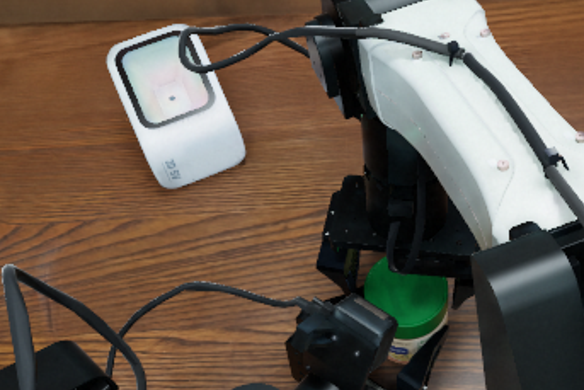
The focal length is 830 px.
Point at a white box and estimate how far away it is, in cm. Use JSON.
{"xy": [201, 140], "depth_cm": 76.9}
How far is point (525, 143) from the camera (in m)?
0.331
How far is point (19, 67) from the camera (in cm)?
87.9
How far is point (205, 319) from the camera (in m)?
0.746
